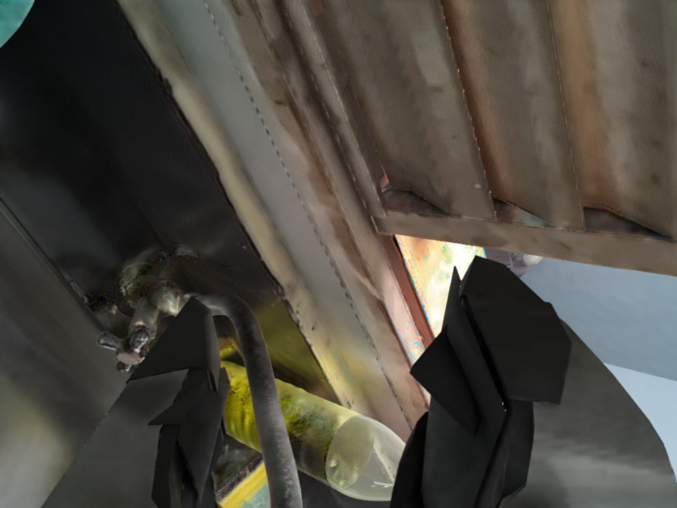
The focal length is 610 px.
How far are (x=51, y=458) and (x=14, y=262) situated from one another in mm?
213

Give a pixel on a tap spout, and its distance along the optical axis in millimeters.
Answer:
[266,403], 308 millimeters

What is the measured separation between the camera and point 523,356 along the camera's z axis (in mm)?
75

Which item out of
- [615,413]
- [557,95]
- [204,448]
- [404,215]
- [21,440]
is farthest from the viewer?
[21,440]

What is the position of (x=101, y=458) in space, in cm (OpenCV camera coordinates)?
(-3.3, 2.9, 8.5)

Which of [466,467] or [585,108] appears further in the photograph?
[585,108]

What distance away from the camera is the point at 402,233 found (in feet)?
1.19

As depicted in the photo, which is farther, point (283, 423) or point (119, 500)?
point (283, 423)

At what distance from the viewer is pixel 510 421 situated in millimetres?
72

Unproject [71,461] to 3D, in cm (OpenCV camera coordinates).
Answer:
(-25.7, 19.9, 58.6)

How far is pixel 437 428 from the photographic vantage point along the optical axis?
0.10 meters

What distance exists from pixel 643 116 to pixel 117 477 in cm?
22.7

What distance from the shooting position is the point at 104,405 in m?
0.59

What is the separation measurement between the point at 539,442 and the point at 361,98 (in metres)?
0.28

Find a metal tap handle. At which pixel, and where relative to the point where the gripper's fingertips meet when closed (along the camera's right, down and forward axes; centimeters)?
(136, 349), offset (-12.6, 4.7, 27.2)

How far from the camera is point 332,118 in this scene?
0.32 metres

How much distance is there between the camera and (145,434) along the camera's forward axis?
87 mm

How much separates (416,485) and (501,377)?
2.19 inches

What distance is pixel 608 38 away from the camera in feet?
0.75
